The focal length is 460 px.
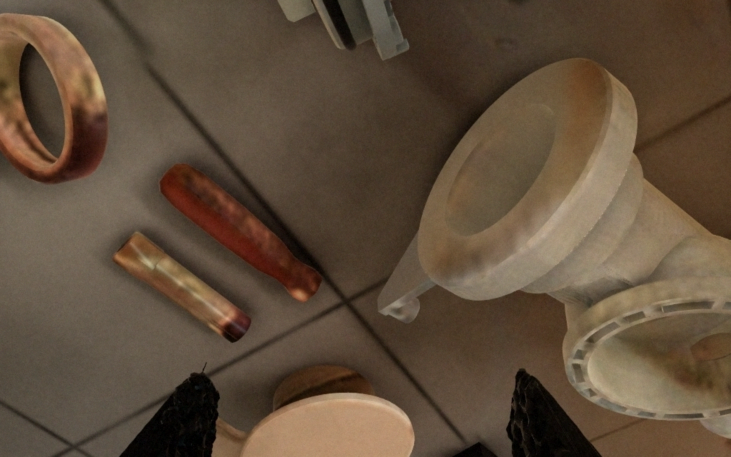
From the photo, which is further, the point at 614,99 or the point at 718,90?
the point at 718,90

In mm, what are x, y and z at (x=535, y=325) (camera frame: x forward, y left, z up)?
(262, -97, -55)

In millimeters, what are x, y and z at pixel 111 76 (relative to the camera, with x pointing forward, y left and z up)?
(179, 99, 59)

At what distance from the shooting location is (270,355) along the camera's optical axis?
26.0 cm

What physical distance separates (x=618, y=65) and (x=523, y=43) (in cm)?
4.3

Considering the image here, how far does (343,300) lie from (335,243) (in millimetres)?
36

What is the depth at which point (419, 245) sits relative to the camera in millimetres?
177

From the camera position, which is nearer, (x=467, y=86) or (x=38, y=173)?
(x=38, y=173)

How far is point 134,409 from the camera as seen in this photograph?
274 millimetres

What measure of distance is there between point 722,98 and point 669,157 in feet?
0.101

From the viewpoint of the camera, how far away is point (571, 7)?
0.585ft

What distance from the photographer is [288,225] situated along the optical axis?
21.8 cm

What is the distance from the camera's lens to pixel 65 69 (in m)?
0.144

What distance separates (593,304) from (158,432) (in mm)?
139

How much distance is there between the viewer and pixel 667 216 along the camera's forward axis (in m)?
0.149

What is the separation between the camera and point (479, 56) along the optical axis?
18.5 centimetres

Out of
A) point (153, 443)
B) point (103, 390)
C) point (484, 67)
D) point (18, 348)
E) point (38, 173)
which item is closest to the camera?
point (153, 443)

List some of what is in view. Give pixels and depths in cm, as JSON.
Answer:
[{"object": "white pump housing", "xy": [497, 226], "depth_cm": 13.6}, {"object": "dark red tool handle", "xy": [197, 200], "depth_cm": 18.6}, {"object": "mottled tape ring", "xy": [17, 143], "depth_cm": 17.2}, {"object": "long socket", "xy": [188, 289], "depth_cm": 21.5}]
